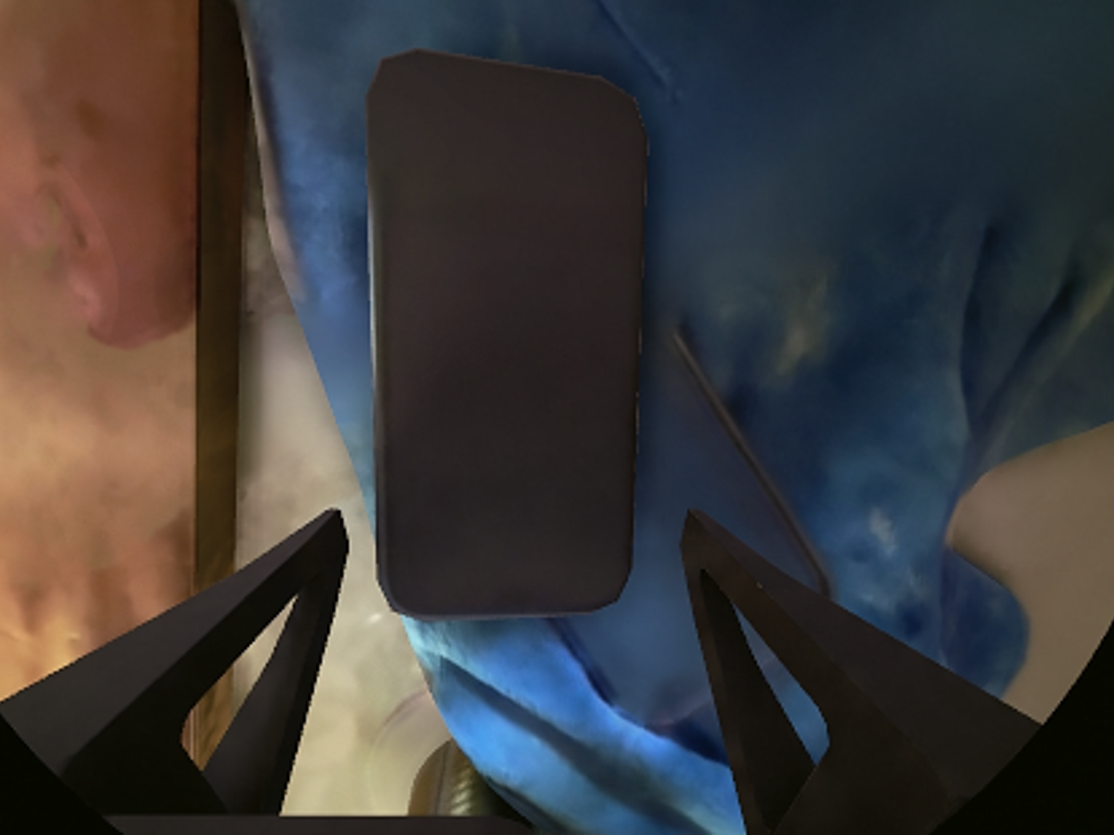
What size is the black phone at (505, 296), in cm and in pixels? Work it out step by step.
Physical size: about 15.5 cm
Edges: (505, 61), (505, 617)
Size in pixels = 617 - 61 = 556 px
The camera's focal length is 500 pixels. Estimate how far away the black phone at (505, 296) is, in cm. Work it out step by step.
Depth = focal length * physical size / size in pixels = 500 * 15.5 / 556 = 13.9 cm
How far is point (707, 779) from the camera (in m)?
0.157
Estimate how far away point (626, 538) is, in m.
0.152
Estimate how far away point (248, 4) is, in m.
0.147
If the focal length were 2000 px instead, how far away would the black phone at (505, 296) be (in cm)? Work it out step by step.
Depth = focal length * physical size / size in pixels = 2000 * 15.5 / 556 = 55.8 cm
